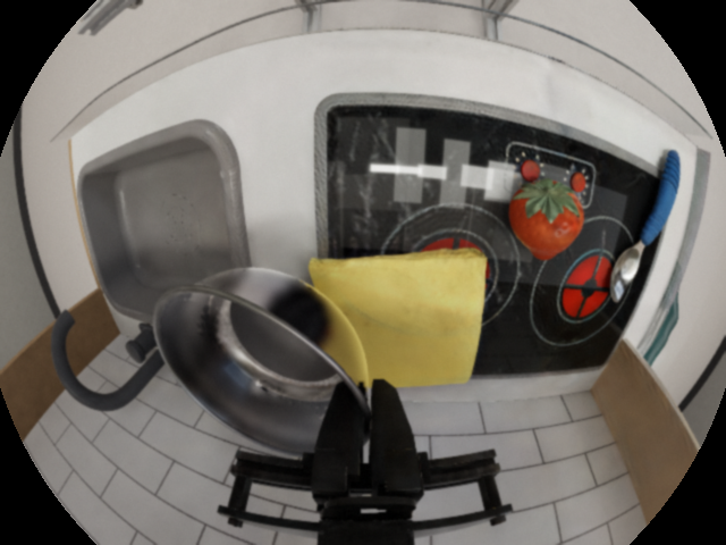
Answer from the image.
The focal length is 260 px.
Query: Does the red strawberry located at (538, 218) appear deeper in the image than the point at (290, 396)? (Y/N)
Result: N.
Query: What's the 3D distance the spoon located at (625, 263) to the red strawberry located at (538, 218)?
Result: 4.8 inches.
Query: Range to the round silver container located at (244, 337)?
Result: 6.0 inches.
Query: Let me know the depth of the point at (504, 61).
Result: 3.8 inches.
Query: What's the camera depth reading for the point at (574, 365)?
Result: 6.8 inches.
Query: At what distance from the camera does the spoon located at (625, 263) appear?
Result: 4.9 inches.
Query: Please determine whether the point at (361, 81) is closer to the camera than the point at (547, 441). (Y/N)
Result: Y.
